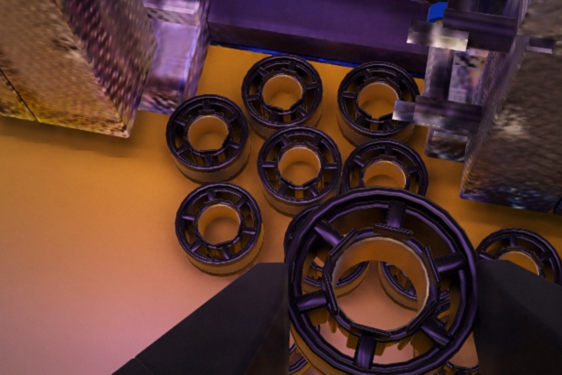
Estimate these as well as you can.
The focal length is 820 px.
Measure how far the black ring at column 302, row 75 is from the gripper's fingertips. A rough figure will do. 0.16 m
